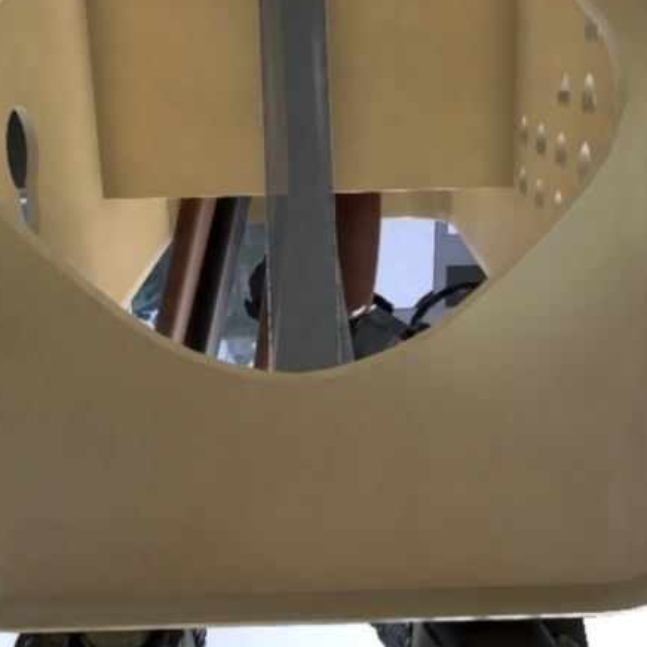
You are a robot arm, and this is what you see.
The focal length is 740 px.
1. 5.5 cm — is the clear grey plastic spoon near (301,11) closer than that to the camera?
No
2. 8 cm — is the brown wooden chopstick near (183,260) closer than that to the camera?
No
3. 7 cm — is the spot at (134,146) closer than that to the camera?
No
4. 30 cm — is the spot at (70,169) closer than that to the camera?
Yes
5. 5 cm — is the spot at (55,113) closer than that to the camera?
No
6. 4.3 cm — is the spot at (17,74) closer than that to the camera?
No
